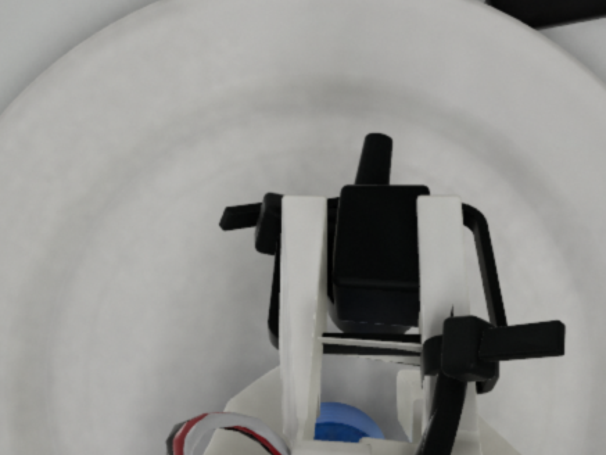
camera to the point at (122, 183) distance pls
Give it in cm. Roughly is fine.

23 centimetres.

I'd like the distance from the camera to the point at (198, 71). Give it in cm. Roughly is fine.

22 centimetres.

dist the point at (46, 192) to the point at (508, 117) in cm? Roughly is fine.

10 centimetres.

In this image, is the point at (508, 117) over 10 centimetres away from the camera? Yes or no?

Yes.

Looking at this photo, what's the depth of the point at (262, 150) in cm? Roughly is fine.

23 centimetres.

